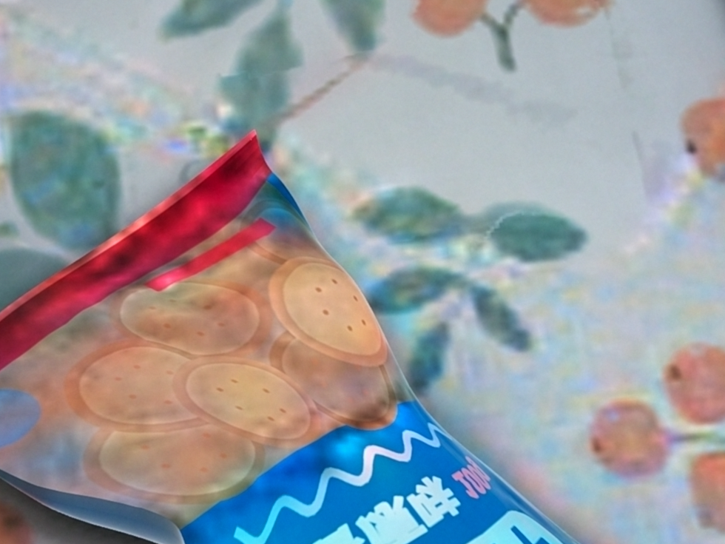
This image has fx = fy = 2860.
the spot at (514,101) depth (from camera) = 29 inches.
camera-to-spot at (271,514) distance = 25 inches.
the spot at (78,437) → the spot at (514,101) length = 6 inches.
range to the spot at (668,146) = 29 inches.
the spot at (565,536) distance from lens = 26 inches.
